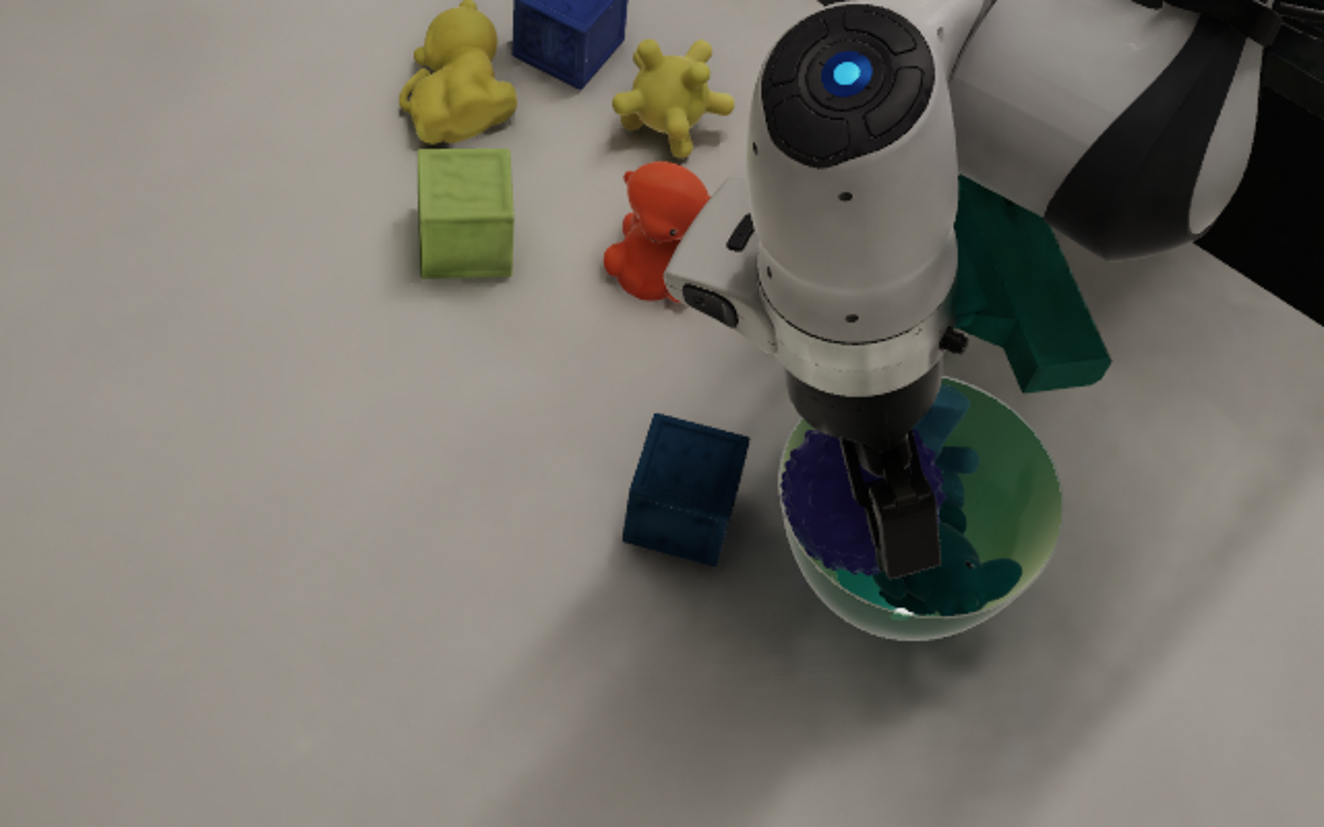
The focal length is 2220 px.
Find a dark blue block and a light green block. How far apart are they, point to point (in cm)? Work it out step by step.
Dark blue block: pixel (675, 462), depth: about 119.4 cm
Light green block: pixel (464, 228), depth: about 127.6 cm
Gap in the image plane: about 17.9 cm
Depth gap = 127.6 - 119.4 = 8.2 cm
Total distance = sqrt(gap in the image plane^2 + depth gap^2) = sqrt(17.9^2 + 8.2^2) = 19.7 cm
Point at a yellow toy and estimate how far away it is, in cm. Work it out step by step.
Position in the image: (437, 102)
Edges: (428, 28), (479, 132)
Size in pixels = sqrt((479 - 428)^2 + (132 - 28)^2) = 116 px
Real size: about 7.4 cm
Depth = focal length * real size / size in pixels = 2220 * 7.4 / 116 = 141.6 cm
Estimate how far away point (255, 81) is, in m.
1.385
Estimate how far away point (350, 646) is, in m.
1.176
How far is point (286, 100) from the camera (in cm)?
137.8
